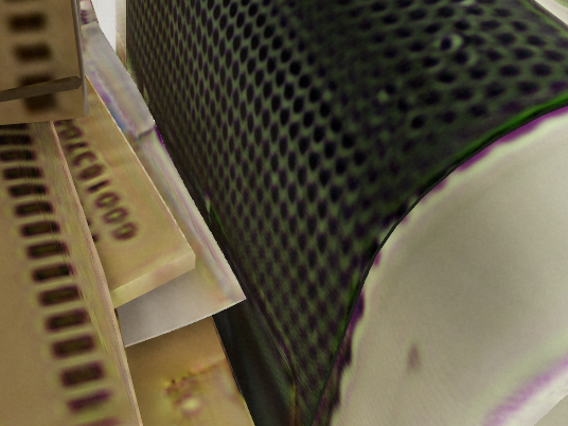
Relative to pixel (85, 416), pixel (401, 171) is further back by 2.7 cm.
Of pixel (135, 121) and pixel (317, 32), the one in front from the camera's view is pixel (317, 32).
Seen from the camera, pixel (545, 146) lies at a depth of 14.5 cm.
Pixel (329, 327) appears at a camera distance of 18.8 cm.
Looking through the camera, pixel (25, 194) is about 17.1 cm away.
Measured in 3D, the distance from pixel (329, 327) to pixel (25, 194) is 8.8 cm.
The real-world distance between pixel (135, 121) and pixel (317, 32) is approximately 8.9 cm.
